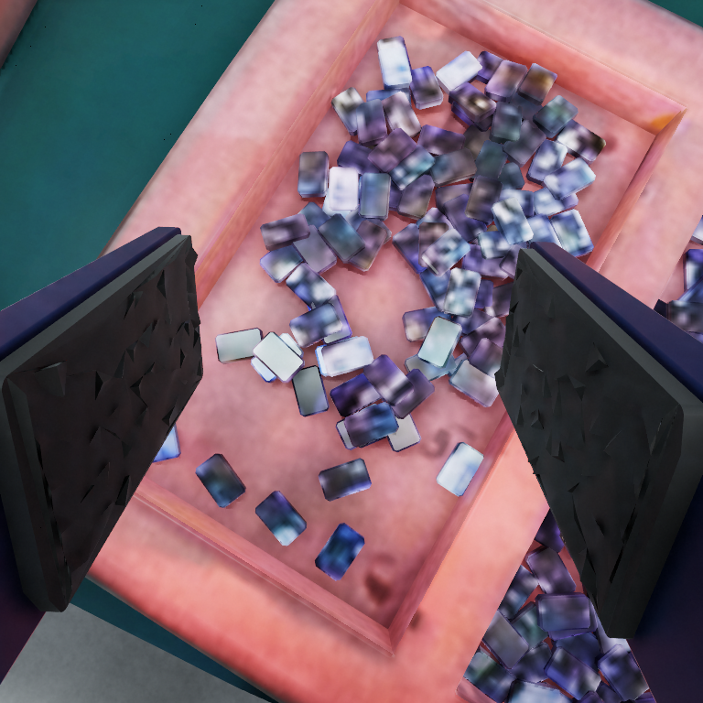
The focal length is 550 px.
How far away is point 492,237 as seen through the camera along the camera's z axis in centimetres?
16.0

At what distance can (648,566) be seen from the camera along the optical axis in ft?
0.155

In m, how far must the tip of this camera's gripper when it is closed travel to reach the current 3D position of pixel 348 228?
0.074

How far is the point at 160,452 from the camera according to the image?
0.155m

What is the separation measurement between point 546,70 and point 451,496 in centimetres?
13.3

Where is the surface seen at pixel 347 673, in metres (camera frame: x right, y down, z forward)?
(-0.001, 0.079, 0.136)

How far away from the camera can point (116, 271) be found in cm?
6.6

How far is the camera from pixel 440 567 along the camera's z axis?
0.461 ft

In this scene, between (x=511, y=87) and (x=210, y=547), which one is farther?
(x=511, y=87)

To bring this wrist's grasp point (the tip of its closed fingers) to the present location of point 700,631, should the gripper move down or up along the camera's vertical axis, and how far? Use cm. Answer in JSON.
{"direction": "down", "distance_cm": 2.7}

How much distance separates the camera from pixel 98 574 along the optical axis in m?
0.139

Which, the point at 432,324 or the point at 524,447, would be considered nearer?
the point at 524,447

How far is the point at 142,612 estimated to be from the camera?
139 mm

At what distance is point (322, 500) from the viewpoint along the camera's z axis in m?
0.156

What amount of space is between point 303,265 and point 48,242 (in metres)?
0.094

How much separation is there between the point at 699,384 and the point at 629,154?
15.4 cm

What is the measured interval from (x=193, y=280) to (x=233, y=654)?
99 mm

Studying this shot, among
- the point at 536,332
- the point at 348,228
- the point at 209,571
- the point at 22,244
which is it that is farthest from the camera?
the point at 22,244

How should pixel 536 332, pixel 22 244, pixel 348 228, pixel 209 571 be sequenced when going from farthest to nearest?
pixel 22 244 > pixel 348 228 > pixel 209 571 > pixel 536 332

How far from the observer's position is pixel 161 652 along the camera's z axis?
47.3 cm

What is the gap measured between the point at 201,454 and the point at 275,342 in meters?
0.038

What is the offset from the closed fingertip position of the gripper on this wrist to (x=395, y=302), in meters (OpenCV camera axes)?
(0.013, -0.008, 0.071)

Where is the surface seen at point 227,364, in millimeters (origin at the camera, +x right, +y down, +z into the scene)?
(-36, 4, 161)

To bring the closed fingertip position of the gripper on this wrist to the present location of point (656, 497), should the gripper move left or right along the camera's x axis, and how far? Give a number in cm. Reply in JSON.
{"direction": "right", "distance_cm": 2.5}

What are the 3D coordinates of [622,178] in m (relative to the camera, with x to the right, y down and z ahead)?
(0.083, -0.053, 0.170)

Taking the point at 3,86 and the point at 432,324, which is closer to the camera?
the point at 432,324

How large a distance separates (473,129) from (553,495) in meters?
0.133
